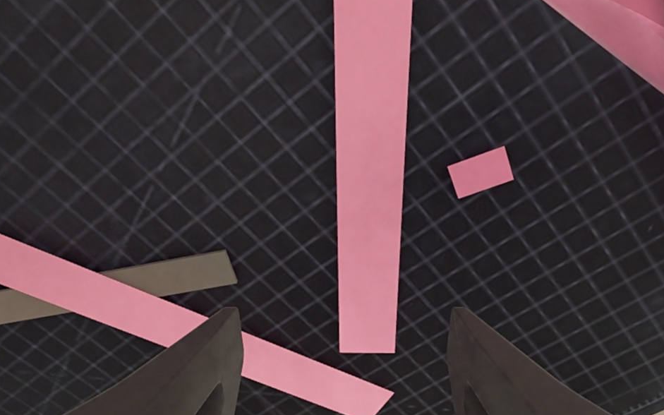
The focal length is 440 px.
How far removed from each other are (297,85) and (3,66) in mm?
84

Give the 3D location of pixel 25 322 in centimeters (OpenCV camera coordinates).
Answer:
(-11.3, 4.2, 17.2)

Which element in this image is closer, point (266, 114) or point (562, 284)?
point (266, 114)

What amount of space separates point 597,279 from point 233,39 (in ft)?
0.47

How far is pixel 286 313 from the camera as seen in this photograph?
0.16 metres

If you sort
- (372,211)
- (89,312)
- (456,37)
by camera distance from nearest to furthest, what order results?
(456,37) → (372,211) → (89,312)

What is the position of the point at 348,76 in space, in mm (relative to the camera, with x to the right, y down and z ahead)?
(5, -37, 121)

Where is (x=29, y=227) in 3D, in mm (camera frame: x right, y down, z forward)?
(-101, 6, 153)

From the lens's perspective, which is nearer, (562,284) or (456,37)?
(456,37)

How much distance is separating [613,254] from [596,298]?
19 millimetres

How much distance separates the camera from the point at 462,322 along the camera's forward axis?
83mm

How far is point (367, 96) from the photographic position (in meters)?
0.12

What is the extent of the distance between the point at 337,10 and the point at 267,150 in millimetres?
46

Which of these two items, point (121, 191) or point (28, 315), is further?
point (28, 315)

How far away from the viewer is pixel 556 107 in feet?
0.40

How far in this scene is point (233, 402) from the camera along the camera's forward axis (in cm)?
9.2

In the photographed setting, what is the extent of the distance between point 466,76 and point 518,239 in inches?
2.29

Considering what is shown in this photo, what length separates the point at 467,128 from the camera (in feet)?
0.42

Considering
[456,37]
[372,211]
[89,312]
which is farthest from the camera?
[89,312]

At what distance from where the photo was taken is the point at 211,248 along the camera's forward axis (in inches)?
5.99

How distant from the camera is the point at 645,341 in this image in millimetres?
160

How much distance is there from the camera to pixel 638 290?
0.493 feet

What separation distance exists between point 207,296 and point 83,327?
51 mm
